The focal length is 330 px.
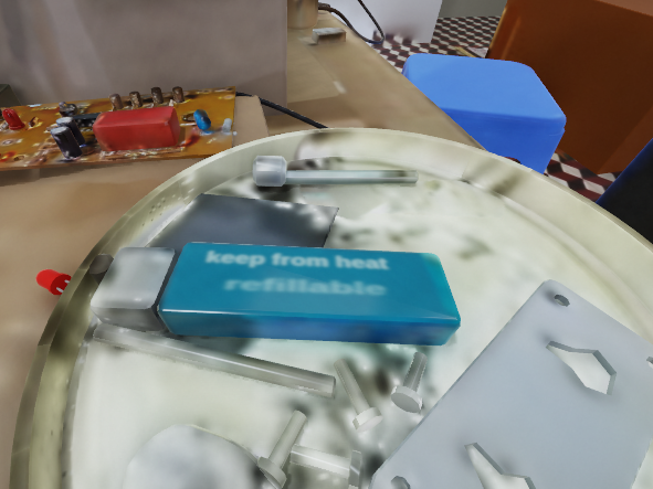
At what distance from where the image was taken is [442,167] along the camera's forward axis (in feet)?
0.418

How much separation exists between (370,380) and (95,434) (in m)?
0.056

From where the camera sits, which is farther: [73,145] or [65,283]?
[73,145]

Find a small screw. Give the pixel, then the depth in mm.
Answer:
(296, 455), 62 mm

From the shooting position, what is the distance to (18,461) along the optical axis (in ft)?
0.166

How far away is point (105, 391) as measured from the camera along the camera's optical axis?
0.222ft

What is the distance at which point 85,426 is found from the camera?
0.206 ft

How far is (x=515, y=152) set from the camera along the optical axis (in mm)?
611

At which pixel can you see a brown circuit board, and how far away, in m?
[73,126], 0.118 m

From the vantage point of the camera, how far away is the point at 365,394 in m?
0.074

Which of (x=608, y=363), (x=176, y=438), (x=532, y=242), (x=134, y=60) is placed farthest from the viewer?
(x=134, y=60)

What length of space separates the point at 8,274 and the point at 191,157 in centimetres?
6.9

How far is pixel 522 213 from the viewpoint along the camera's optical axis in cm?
11.6

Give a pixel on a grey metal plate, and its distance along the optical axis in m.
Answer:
(515,428), 0.071 m

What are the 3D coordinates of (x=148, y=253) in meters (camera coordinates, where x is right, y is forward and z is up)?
(-0.044, 0.078, -0.002)

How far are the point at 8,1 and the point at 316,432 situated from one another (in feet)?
0.753

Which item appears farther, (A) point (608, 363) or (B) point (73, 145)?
(B) point (73, 145)

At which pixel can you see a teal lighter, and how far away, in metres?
[315, 289], 0.076 metres

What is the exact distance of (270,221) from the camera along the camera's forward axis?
0.103 m

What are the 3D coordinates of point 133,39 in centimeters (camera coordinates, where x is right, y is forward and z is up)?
(-10.6, 16.4, 11.2)

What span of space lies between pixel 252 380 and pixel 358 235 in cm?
5.2
